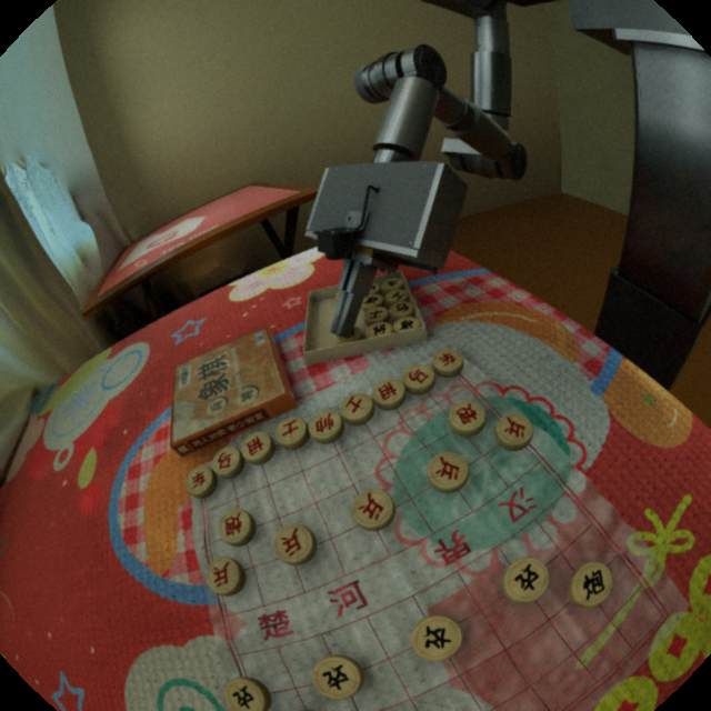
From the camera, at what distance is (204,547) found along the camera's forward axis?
0.188m

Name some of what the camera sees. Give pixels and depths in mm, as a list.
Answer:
- side table (249, 210): 972 mm
- cardboard box (232, 406): 272 mm

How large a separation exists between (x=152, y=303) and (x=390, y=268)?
4.951ft

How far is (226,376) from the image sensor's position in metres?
0.307

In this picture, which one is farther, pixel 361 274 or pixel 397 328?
pixel 397 328

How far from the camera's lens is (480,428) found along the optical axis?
21.2cm

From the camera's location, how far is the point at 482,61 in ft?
1.200

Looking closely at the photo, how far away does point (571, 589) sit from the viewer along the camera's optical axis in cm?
11.4

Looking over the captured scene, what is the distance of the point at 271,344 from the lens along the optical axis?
1.077 feet

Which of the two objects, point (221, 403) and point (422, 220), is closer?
point (422, 220)

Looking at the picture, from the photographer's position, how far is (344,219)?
0.283m

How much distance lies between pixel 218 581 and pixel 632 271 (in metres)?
0.548

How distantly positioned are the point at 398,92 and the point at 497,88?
0.338m

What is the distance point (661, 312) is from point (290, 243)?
1344 mm

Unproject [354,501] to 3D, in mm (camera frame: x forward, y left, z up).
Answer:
(191, 0, -94)

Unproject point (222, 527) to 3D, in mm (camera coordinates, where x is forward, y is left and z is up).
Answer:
(191, 94, -122)

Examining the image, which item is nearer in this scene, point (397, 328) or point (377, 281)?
point (397, 328)

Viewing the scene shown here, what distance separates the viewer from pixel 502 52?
0.346m
